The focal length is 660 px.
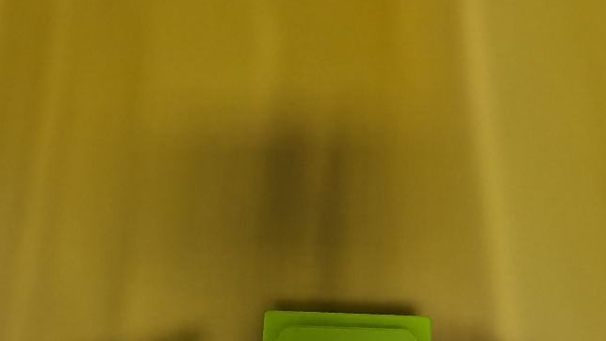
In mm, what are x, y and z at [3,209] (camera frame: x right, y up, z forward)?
(-67, -8, 157)

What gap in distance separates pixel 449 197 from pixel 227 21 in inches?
2.78

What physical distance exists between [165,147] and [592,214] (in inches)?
3.97

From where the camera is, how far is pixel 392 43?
6.45 inches

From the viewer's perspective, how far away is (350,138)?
0.16m

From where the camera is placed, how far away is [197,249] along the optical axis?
152 mm

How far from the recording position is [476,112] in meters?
0.16

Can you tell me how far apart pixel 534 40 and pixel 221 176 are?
0.09 meters

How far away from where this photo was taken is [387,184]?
0.15 m

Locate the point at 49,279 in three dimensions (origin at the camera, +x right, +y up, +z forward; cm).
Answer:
(-5.5, -2.3, 15.2)

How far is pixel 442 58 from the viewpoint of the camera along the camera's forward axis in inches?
6.38

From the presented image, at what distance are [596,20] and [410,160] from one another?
62 millimetres

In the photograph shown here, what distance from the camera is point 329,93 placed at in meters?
0.16

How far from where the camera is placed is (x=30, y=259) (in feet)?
0.51

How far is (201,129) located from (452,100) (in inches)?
2.41

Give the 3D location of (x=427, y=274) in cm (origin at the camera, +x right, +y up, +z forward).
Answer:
(2.8, -2.3, 14.8)

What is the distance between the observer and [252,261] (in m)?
0.15
